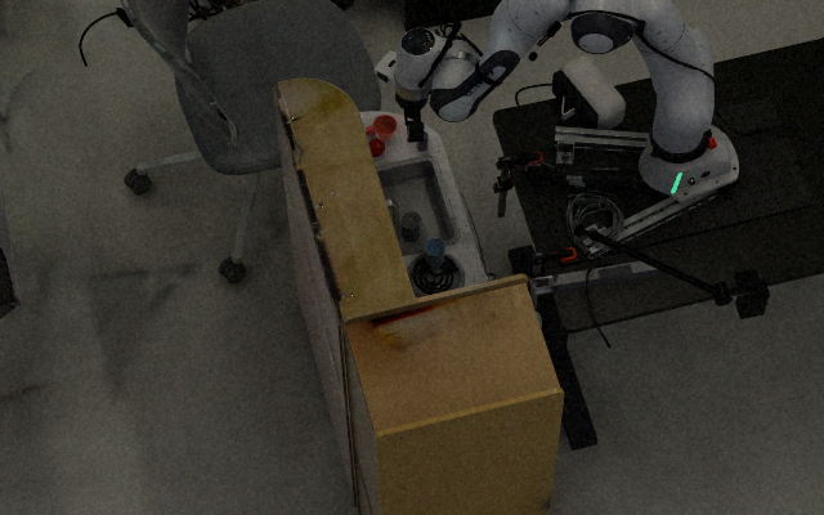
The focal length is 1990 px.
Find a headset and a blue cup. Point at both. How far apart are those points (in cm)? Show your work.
Headset: pixel (592, 85), depth ≈ 456.7 cm
Blue cup: pixel (433, 247), depth ≈ 458.0 cm
Offset in the image plane ≈ 52.2 cm
Depth offset = 458.0 − 456.7 = 1.3 cm
Straight-line distance = √(offset in the image plane² + depth offset²) = √(52.2² + 1.3²) = 52.2 cm
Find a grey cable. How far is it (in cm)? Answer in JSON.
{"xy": [595, 200], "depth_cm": 447.9}
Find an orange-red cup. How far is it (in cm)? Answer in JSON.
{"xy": [386, 130], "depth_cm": 478.9}
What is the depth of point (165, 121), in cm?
548.2
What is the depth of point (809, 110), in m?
4.64
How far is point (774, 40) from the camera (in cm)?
559.5
